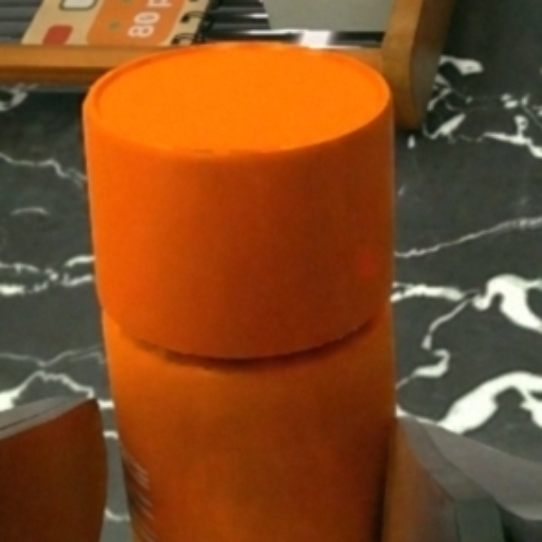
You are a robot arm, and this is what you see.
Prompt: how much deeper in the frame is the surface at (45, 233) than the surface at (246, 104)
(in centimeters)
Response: 37.4

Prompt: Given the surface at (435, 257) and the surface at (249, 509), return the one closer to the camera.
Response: surface at (249, 509)

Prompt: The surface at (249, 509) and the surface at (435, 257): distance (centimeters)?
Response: 32.1

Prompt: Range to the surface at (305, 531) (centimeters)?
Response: 12.1

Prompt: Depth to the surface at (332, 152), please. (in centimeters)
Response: 10.3

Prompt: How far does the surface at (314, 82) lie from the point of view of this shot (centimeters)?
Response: 11.6

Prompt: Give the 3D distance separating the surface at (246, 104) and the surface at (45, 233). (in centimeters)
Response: 38.4

